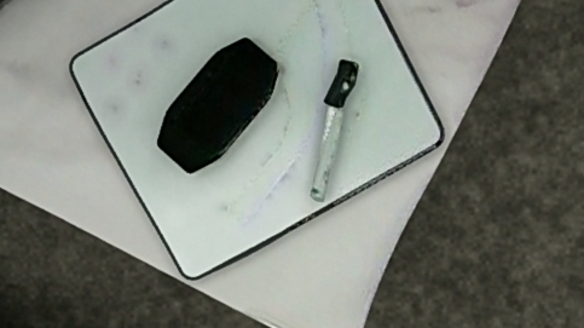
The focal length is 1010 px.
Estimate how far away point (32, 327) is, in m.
1.579
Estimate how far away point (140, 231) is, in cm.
86.5
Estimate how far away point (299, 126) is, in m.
0.855
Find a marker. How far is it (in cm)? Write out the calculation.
Pixel: (333, 127)
Opposite edges: (318, 202), (335, 107)
Apparent size = √((335 − 318)² + (202 − 107)²) = 97 px
Real size ≈ 7.9 cm
Distance = focal length × real size ÷ apparent size = 1010 × 7.9 ÷ 97 = 82.3 cm
